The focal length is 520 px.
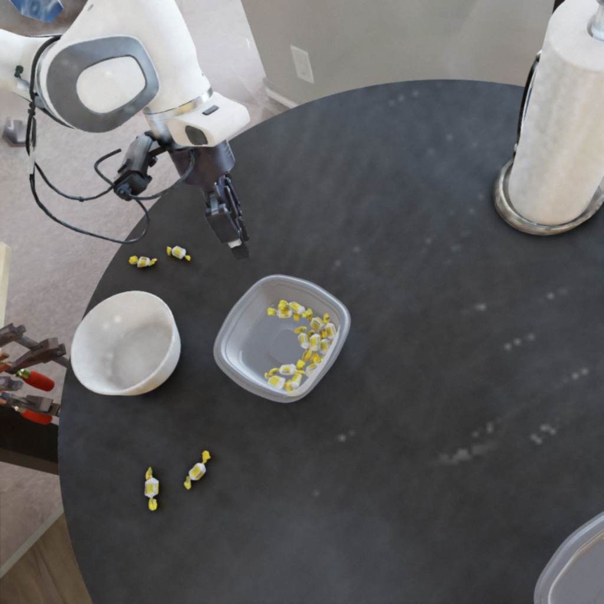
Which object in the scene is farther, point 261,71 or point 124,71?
point 261,71

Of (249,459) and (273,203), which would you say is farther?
(273,203)

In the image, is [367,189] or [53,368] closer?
[367,189]

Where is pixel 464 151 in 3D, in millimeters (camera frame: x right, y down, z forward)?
(271, -251, 873)

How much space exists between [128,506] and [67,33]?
592 millimetres

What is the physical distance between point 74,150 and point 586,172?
6.789 feet

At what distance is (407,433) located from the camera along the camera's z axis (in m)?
0.695

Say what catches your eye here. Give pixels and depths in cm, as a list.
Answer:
- white bowl [113, 335]: 82.9 cm
- metal paper towel holder [512, 213]: 78.1 cm

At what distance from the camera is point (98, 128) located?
56.1cm

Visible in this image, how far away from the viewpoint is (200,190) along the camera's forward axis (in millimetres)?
957

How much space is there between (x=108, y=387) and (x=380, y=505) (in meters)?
0.421

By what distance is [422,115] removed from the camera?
0.926m

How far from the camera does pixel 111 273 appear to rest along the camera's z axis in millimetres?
915

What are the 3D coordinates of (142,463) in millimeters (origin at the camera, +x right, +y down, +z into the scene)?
(-230, 232, 753)

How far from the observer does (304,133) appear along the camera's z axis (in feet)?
3.165

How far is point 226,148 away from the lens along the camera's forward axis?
2.174ft

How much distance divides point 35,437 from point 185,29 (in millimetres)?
823

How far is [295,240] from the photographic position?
2.840 feet
